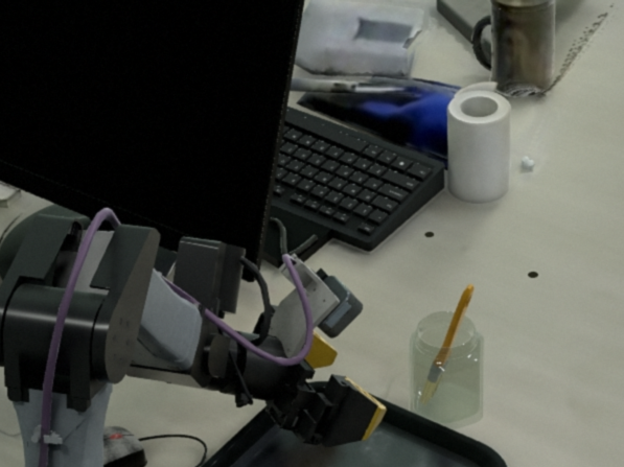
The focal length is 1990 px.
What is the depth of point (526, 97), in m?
2.29
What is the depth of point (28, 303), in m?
1.41
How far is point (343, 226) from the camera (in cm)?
210.7
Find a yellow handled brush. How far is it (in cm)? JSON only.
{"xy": [448, 343], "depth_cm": 181.4}
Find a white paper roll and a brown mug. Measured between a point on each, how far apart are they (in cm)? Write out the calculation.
White paper roll: at (469, 174), depth ≈ 211.9 cm
Brown mug: at (523, 61), depth ≈ 225.4 cm
Offset in the image plane ≈ 15.8 cm
Depth offset = 225.4 - 211.9 = 13.5 cm
Distance = √(offset in the image plane² + depth offset²) = √(15.8² + 13.5²) = 20.8 cm
